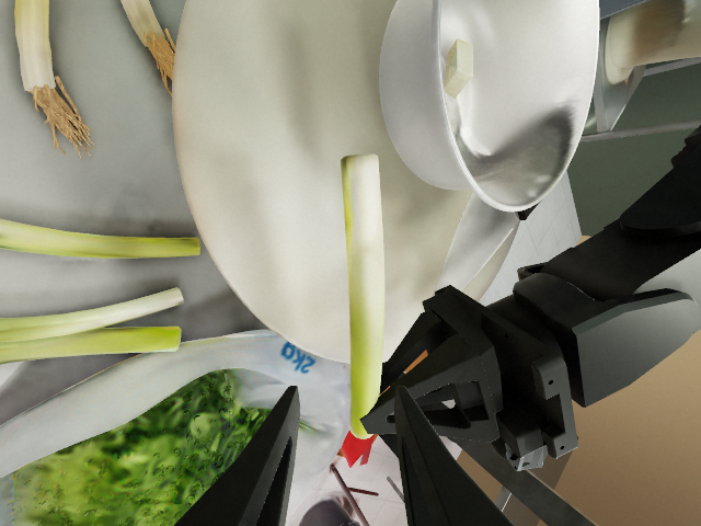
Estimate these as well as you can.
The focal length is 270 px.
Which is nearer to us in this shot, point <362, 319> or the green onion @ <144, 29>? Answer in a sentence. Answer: That would be point <362, 319>.
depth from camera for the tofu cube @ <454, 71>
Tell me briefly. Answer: Roughly 21.2 cm.
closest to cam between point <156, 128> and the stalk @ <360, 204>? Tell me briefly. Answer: The stalk @ <360, 204>, it seems.
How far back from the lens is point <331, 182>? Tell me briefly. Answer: Depth: 19.0 cm.
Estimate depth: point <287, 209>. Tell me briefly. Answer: Roughly 17.7 cm.
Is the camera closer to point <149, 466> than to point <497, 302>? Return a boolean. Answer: false
